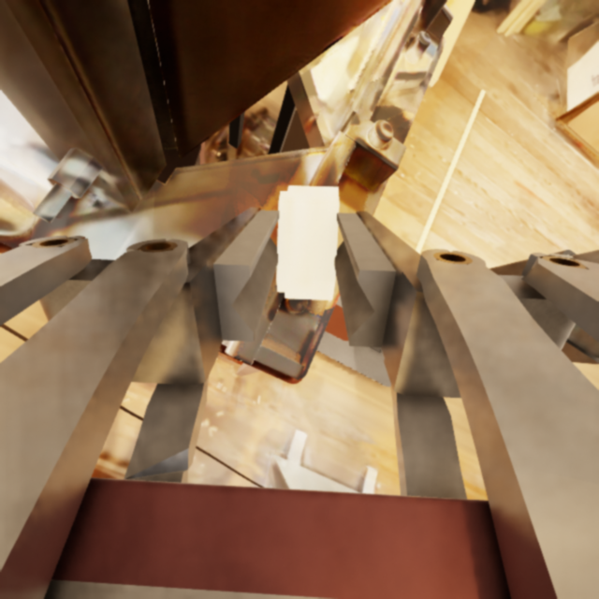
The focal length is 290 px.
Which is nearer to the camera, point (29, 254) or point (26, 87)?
point (29, 254)

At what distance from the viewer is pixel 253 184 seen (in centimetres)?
19.6

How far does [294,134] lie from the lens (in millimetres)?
1250

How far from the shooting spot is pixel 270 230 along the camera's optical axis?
0.09m

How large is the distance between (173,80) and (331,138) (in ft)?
0.42

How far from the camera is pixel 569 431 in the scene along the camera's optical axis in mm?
18

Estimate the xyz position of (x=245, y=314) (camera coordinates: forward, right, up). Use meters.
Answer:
(0.068, -0.013, -0.003)

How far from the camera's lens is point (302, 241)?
115mm

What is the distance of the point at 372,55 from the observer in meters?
0.24

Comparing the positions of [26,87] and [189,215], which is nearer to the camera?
[26,87]

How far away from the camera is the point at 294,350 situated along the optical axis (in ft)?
0.60

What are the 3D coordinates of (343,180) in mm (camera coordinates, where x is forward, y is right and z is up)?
(219, 34, 90)

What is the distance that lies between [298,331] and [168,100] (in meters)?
0.14

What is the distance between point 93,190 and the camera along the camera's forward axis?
0.530 feet

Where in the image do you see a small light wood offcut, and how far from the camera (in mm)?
(314, 262), 116 mm

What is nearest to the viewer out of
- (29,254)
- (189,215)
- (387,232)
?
(29,254)

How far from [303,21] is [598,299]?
0.14 meters
